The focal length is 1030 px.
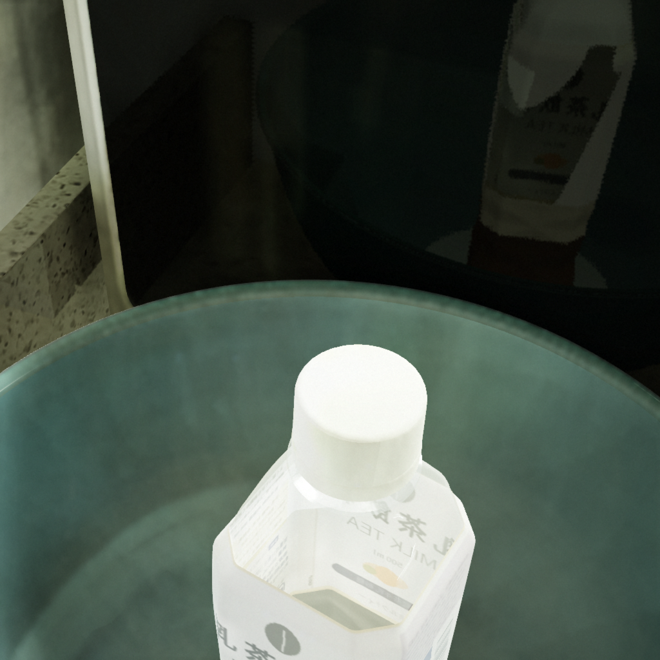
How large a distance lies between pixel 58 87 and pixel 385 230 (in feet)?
0.59

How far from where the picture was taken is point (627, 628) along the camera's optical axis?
15.05 inches

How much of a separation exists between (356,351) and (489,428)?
7.38 inches

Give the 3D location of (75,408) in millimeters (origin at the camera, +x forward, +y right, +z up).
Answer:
(389, -96, -30)

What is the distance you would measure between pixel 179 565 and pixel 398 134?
195 mm

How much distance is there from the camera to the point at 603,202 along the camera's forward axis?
14.30 inches

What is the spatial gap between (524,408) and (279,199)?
0.421ft

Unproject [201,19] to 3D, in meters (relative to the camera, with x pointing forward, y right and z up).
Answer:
(0.375, -0.047, 0.113)

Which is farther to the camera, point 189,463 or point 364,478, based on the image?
point 189,463

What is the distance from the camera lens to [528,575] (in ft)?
1.36

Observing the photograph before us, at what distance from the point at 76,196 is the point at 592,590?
0.29 metres

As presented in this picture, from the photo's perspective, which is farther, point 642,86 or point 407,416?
point 642,86

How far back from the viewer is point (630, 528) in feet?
1.26

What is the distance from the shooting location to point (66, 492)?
1.296ft

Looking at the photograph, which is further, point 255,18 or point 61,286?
point 61,286

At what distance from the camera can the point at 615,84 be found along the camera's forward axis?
0.33 m

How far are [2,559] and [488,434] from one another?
0.19 metres

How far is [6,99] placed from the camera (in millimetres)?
441

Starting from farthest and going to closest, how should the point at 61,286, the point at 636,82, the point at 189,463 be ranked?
the point at 61,286, the point at 189,463, the point at 636,82

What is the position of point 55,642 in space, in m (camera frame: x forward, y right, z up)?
(0.387, -0.103, -0.117)

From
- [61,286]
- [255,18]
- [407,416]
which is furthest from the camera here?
[61,286]

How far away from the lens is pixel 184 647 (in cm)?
41.8

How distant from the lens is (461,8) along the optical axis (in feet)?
1.10
